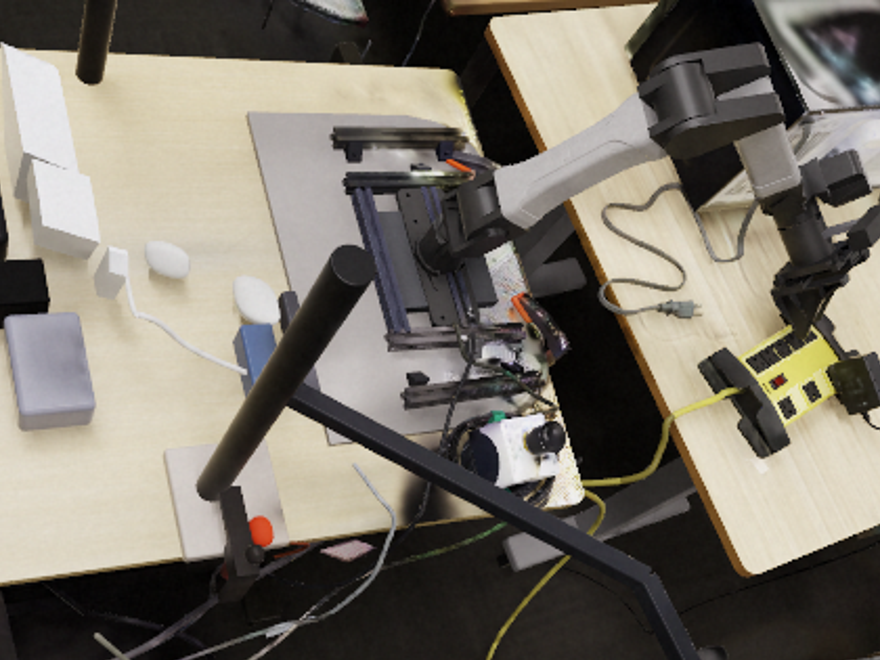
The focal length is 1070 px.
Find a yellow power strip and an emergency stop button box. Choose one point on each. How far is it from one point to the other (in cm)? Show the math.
Yellow power strip: at (778, 350), depth ≈ 151.4 cm
Emergency stop button box: at (524, 457), depth ≈ 125.8 cm
Difference in the image plane ≈ 42.3 cm
Depth difference = 151.4 − 125.8 = 25.6 cm
Total distance = √(difference in the image plane² + depth difference²) = √(42.3² + 25.6²) = 49.4 cm
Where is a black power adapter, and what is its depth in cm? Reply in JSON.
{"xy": [849, 382], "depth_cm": 150.0}
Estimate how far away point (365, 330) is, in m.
1.346
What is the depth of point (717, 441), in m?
1.478
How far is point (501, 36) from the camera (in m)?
1.605
